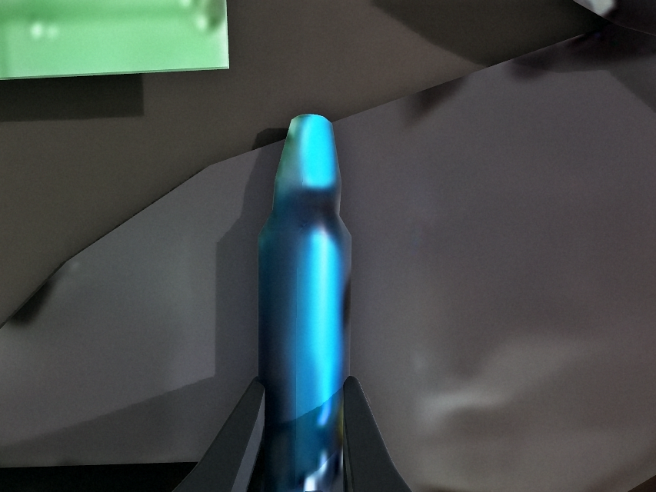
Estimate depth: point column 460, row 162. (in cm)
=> roughly 13.7 centimetres
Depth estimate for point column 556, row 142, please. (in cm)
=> roughly 13.6 centimetres
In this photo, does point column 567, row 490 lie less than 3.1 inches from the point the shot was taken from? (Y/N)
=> N
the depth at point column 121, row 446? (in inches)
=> roughly 5.5 inches
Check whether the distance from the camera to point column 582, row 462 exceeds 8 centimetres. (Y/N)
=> Y
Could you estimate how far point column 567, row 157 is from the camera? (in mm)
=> roughly 136 millimetres
